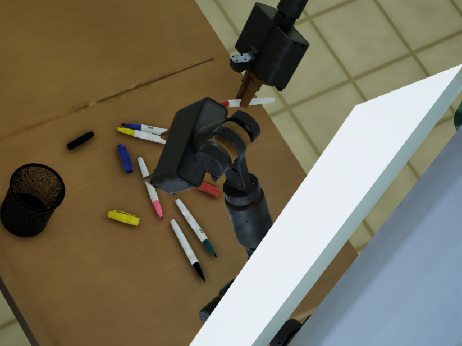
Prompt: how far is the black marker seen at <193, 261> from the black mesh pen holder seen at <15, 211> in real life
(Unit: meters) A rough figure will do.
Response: Somewhere around 0.3 m.

